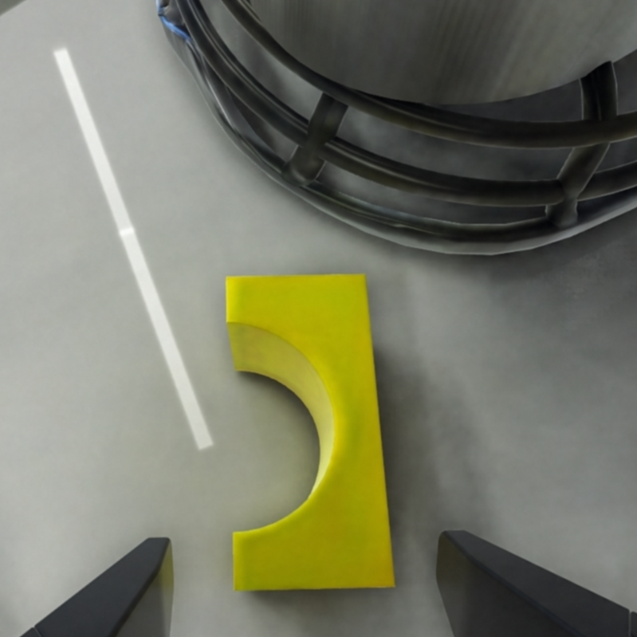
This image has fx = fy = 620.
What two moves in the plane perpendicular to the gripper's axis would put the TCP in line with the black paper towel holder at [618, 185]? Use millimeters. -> Right 75 millimeters, up 65 millimeters.
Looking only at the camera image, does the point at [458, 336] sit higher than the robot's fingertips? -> Yes.
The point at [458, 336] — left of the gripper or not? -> No.
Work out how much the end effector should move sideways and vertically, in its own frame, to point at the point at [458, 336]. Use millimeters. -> Right 44 millimeters, up 30 millimeters.
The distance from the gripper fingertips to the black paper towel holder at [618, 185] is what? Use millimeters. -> About 112 millimeters.
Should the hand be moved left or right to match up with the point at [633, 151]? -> Right.
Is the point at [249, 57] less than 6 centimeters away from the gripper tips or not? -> No.
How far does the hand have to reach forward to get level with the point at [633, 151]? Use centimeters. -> About 8.4 centimeters.
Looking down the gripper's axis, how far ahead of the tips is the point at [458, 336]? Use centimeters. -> About 5.6 centimeters.
